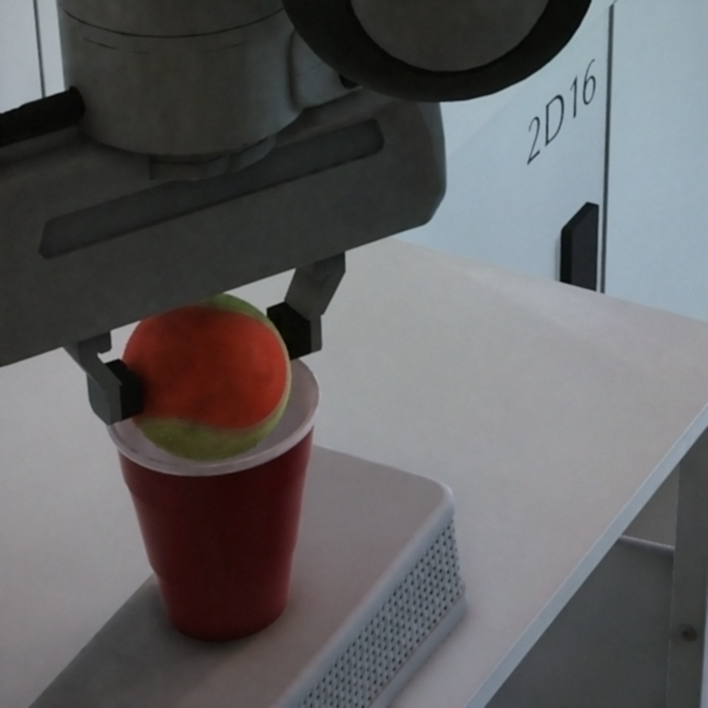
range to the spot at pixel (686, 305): 9 ft
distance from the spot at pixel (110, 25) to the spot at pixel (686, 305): 6 ft
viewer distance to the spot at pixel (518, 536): 4 ft
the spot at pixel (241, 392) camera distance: 3 ft
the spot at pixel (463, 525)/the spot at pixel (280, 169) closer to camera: the spot at pixel (280, 169)
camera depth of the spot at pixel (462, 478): 4 ft
